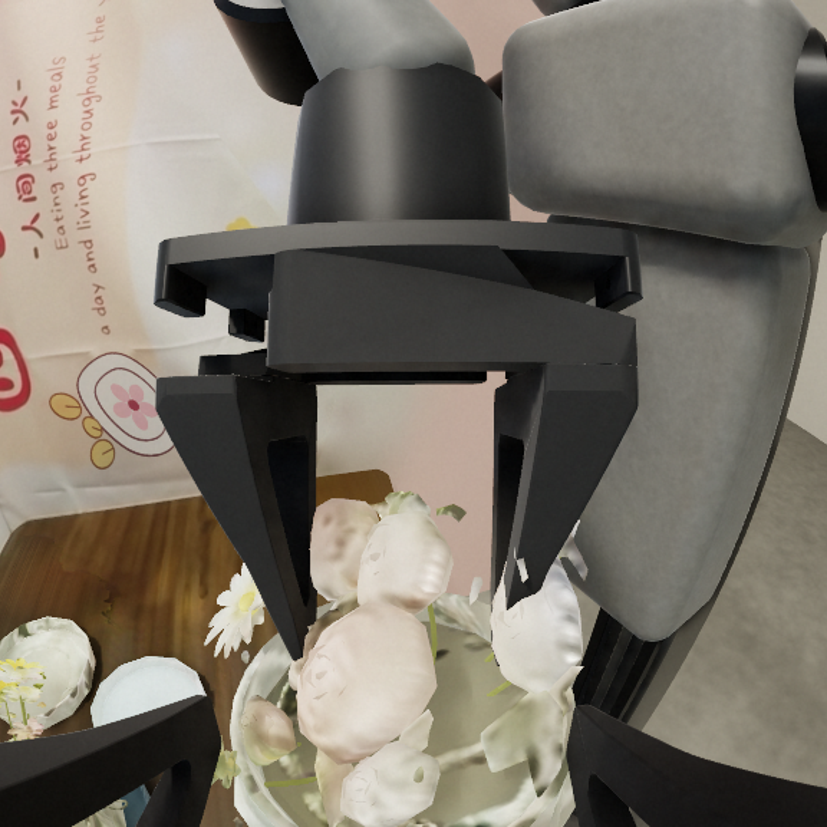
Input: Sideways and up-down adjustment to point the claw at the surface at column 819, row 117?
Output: Right: 6.6 inches; up: 7.1 inches.
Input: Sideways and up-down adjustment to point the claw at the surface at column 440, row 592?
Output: Right: 0.4 inches; up: 0.8 inches.
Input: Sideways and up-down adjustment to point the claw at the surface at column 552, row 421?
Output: Right: 1.2 inches; up: 2.4 inches.
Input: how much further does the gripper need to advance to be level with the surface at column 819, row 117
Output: 2.3 inches.
